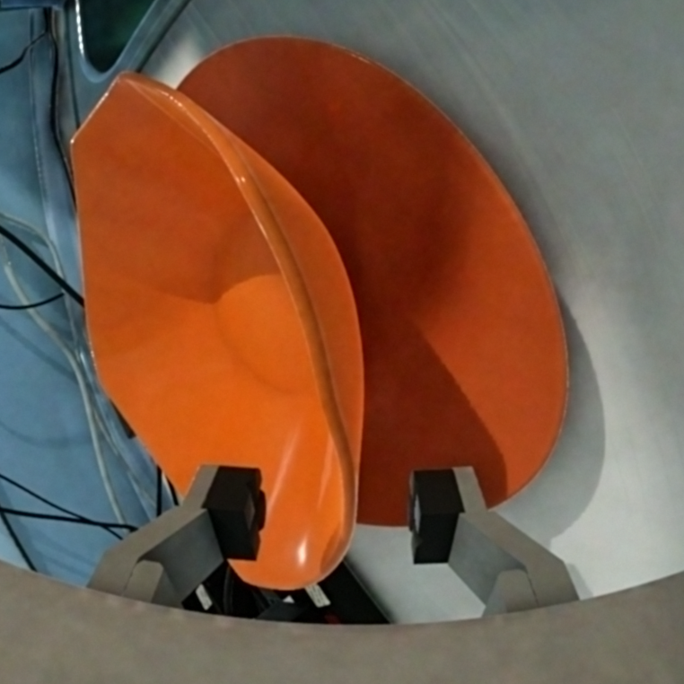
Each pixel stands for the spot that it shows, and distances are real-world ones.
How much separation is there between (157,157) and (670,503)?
0.806 ft

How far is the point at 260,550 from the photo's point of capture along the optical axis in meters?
0.168

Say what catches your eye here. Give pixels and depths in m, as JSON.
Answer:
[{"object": "orange bowl", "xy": [218, 341], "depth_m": 0.221}]

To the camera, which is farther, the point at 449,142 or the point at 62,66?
the point at 62,66

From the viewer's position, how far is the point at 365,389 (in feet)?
0.585

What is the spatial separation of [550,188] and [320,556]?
14.1cm

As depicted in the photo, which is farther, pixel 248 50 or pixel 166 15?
pixel 166 15

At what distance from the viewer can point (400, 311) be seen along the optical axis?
0.154 meters

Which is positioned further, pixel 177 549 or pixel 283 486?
pixel 283 486

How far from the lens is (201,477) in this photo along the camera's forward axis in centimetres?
9.2

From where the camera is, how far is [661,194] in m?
0.095

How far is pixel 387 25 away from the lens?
131mm

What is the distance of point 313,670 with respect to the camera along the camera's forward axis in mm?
43

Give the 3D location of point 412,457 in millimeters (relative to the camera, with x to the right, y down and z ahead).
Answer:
(28, 46, 165)

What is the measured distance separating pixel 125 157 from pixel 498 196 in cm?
15.4

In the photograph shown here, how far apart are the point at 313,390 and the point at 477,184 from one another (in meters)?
0.113

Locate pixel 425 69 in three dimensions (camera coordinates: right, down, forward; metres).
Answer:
(0.029, -0.098, 0.130)

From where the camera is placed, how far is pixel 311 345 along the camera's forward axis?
8.1 cm
